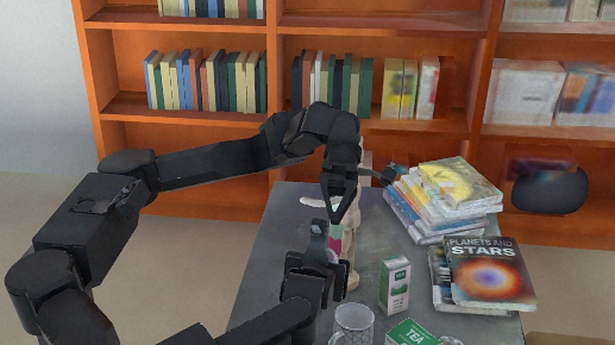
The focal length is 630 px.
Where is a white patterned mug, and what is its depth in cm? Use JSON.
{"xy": [357, 332], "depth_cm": 122.7}
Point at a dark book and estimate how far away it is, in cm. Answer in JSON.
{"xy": [503, 264], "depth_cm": 143.7}
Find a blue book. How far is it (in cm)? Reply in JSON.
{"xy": [426, 229], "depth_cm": 158.7}
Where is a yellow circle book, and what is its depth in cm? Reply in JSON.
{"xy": [462, 193], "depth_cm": 158.7}
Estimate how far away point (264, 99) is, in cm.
274.7
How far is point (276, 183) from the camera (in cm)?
187.5
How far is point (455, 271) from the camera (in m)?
1.430
